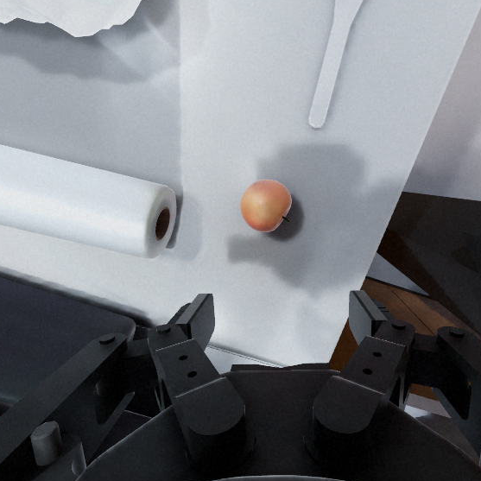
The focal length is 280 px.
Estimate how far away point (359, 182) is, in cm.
26.7
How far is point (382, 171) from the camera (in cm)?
26.4
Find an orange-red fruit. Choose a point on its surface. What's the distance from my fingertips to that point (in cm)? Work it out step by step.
Where the fingertips would meet: pixel (281, 307), depth: about 15.4 cm
Orange-red fruit: pixel (270, 204), depth: about 22.6 cm
Forward = object depth - fingertip depth = 22.6 - 15.4 = 7.2 cm
Right of the fingertips: about -0.8 cm
Down from the fingertips: about -6.7 cm
Straight-line distance = sqrt(forward^2 + right^2 + down^2) = sqrt(7.2^2 + (-0.8)^2 + (-6.7)^2) = 9.9 cm
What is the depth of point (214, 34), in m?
0.239
